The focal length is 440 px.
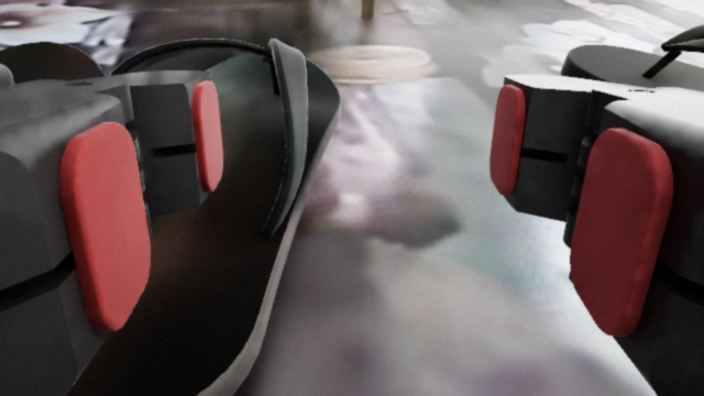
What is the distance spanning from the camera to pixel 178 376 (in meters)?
0.110

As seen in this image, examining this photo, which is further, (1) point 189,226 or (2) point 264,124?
(2) point 264,124

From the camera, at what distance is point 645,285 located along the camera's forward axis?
0.226ft

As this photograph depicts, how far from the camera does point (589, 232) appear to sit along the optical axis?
0.284 feet

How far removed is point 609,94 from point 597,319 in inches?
2.03

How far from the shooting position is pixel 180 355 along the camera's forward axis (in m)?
0.116

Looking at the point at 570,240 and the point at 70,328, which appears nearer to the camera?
the point at 70,328

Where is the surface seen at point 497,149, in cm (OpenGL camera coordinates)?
(5.0, 1.7, -15.3)

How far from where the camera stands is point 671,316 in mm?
64

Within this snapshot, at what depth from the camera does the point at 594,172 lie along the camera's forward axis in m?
0.086

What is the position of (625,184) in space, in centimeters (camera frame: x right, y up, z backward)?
(4.5, 0.2, -7.3)

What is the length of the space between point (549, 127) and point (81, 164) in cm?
11.5

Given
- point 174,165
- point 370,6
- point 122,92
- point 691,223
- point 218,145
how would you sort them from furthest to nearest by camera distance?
point 370,6 > point 218,145 > point 174,165 > point 122,92 > point 691,223

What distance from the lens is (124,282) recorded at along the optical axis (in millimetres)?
80

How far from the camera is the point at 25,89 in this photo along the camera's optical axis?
9.5 cm

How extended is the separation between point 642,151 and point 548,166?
0.062 meters

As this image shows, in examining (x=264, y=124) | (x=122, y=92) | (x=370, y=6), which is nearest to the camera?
(x=122, y=92)

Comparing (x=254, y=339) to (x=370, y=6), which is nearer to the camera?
(x=254, y=339)

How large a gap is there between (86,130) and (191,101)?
6.1 centimetres

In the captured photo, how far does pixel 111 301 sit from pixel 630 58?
362 millimetres

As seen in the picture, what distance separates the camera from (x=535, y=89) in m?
0.126

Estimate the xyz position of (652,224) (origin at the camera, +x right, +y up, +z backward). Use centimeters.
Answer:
(4.4, -0.4, -6.6)
